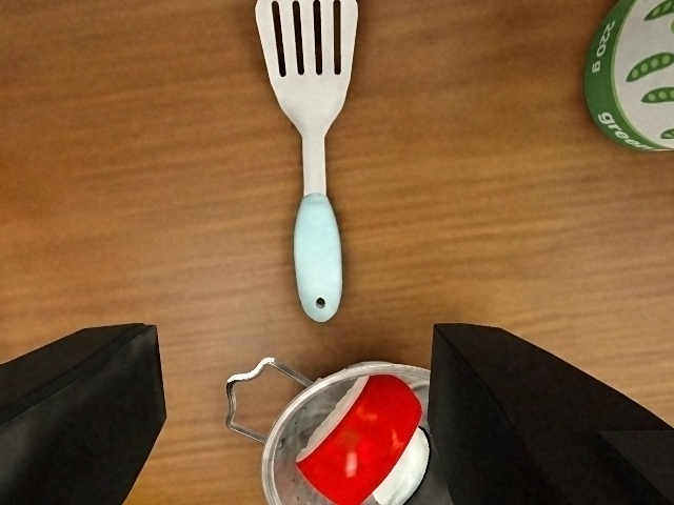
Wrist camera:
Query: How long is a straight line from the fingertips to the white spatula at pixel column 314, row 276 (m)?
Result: About 0.079 m straight-line.
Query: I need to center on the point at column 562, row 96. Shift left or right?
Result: Going by the photo, right.
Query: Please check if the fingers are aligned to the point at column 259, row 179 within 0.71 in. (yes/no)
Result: no
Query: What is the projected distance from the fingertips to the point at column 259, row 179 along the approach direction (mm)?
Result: About 89 mm.
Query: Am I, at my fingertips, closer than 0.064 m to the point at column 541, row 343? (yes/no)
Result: no
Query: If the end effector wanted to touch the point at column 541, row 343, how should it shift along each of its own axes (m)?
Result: It's 0.105 m right, 0.041 m down and 0.091 m forward.
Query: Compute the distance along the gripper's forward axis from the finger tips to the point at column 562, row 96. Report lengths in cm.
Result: Estimated 8.9 cm.
